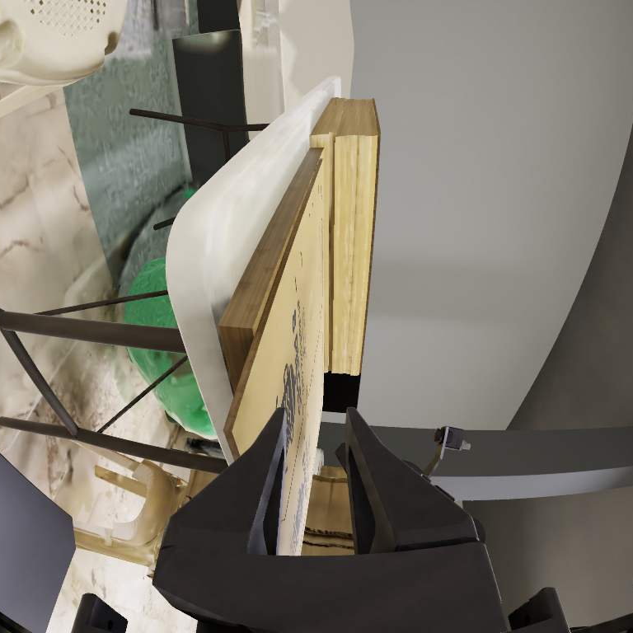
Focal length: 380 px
Q1. How much up or down, in end-effector terms, separates the jaws' aim from pixel (x=297, y=488)? No need to be exact.
A1. That's 29 centimetres down, gripper frame.

Q2. What's the distance between the gripper's fingertips and pixel (x=256, y=281)? No need to be exact.
A2. Looks like 12 centimetres.

Q3. Pixel (x=293, y=503): lateral and vertical shift needed to align the TCP? No need to be exact.
A3. 2 centimetres left and 28 centimetres down should do it.

Q4. How far to the left or right of where the gripper is pointing is pixel (x=297, y=488)? No need to be exact.
A4. Something like 2 centimetres left.

Q5. How far does the camera sit from pixel (x=297, y=488)? No need to be exact.
A5. About 44 centimetres.

Q6. How much more must the gripper move forward for its fingers to be level with pixel (x=293, y=503)? No need to be exact.
A6. 14 centimetres or so.

